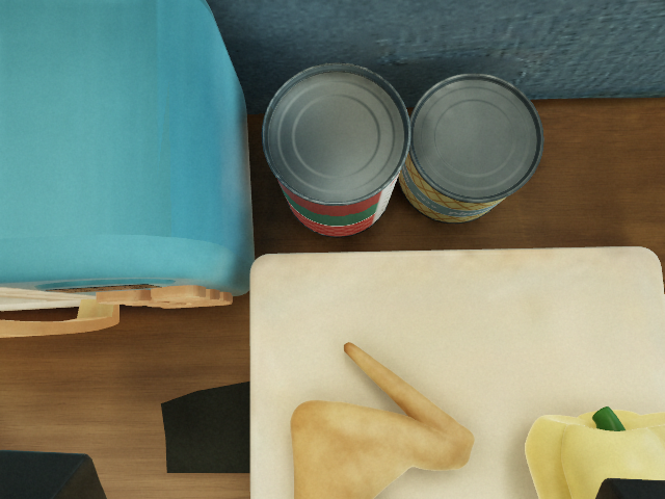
1. What is the depth value of the toy chicken wing at x=376, y=438?
about 14.9 cm
2. Give an estimate of the distance between the food can at x=348, y=108 and the low tin can at x=470, y=162.
about 6.5 cm
3. At what distance from the camera does the food can at x=348, y=108 appear?
about 21.0 cm
4. Looking at this photo, what's the depth of the low tin can at x=470, y=162?
about 23.1 cm
5. Please estimate how far the toy chicken wing at x=376, y=438 lies from point x=4, y=209.
about 12.5 cm
6. Tell me the distance from the camera to point x=151, y=444.
about 26.7 cm
7. Let me check the distance from point x=447, y=149 to point x=383, y=153.
about 4.3 cm
